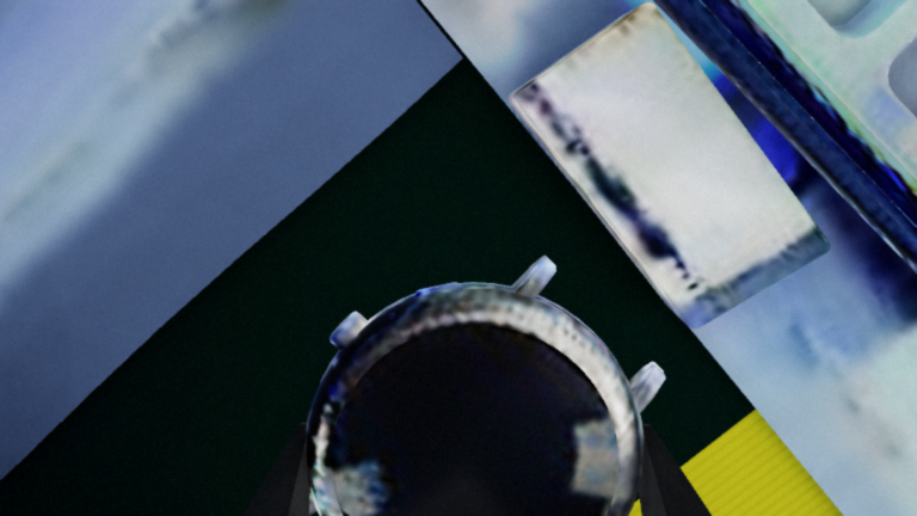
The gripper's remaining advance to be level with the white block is 0.060 m.
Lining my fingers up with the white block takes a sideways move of 0.039 m to the right.
